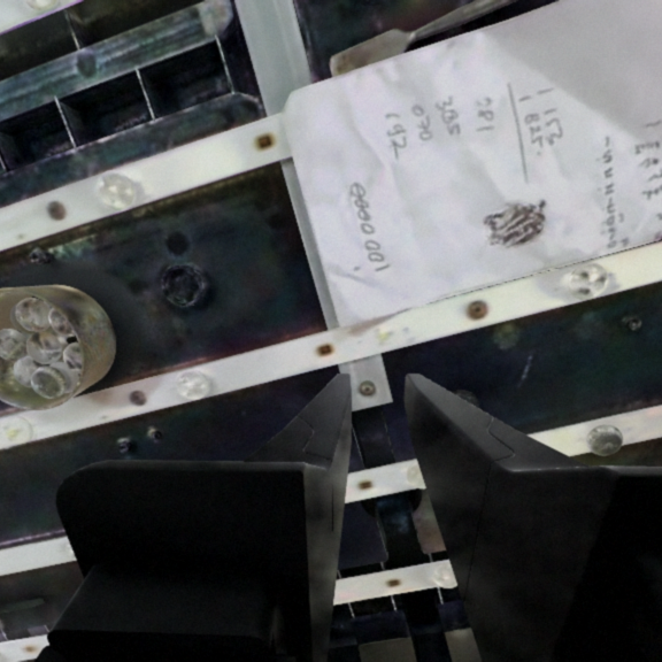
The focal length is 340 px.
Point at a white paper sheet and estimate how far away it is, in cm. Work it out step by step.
Position in the image: (418, 198)
Edges: (495, 24), (566, 265)
Span in the image = √((566 - 495)² + (265 - 24)²) = 251 px
Actual span ≈ 9.4 cm
Depth = focal length × actual span / span in the image = 340 × 9.4 / 251 = 12.7 cm
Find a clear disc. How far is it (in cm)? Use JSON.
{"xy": [53, 377], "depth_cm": 15.4}
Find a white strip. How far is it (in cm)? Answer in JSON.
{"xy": [352, 592], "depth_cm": 19.4}
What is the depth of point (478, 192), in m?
0.138
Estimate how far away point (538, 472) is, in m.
0.047
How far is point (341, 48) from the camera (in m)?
0.135
